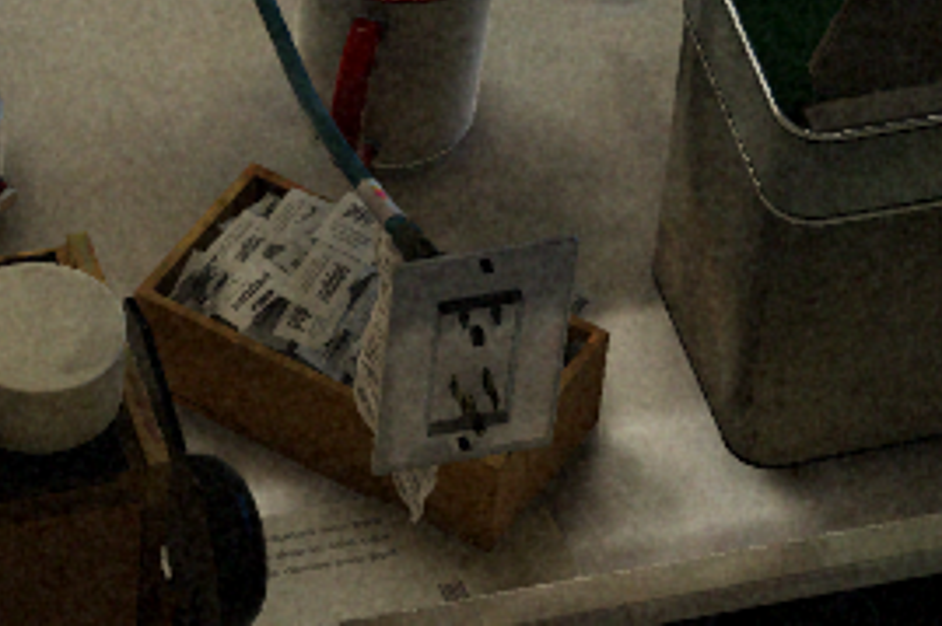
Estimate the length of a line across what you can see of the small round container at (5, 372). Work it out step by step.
Actual span ~ 7.3 cm
Opposite edges: (30, 453), (42, 262)
Span in pixels = sqrt((42 - 30)**2 + (453 - 262)**2) = 191 px
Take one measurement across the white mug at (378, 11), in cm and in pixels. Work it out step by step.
Actual span ~ 8.0 cm
Opposite edges: (298, 9), (489, 15)
Span in pixels = sqrt((489 - 298)**2 + (15 - 9)**2) = 191 px
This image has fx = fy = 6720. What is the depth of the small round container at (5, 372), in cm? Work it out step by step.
Depth = focal length * actual span / span in pixels = 6720 * 7.3 / 191 = 256.8 cm
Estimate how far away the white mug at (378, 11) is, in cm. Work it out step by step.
Depth = focal length * actual span / span in pixels = 6720 * 8.0 / 191 = 281.5 cm
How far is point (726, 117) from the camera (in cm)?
267.5
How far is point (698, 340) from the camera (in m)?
2.771
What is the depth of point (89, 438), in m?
2.494
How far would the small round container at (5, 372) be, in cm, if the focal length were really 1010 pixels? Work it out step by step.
Depth = focal length * actual span / span in pixels = 1010 * 7.3 / 191 = 38.6 cm
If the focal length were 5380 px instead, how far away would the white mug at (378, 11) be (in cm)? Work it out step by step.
Depth = focal length * actual span / span in pixels = 5380 * 8.0 / 191 = 225.3 cm
